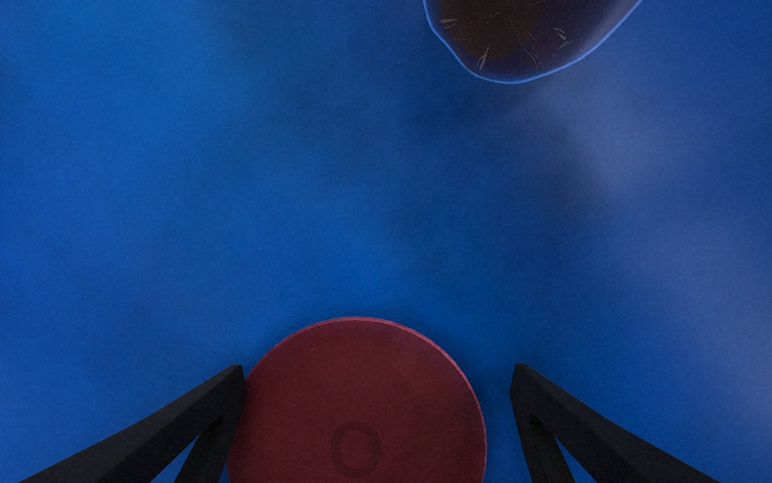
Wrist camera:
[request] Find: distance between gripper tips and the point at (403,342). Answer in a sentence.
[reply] The separation between the fingertips and the point at (403,342) measures 1.4 cm.
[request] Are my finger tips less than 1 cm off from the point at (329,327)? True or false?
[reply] false
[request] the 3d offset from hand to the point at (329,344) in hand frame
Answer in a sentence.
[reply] The displacement from the fingertips to the point at (329,344) in the end-effector frame is 1.7 cm to the left, 0.9 cm up and 0.6 cm forward.
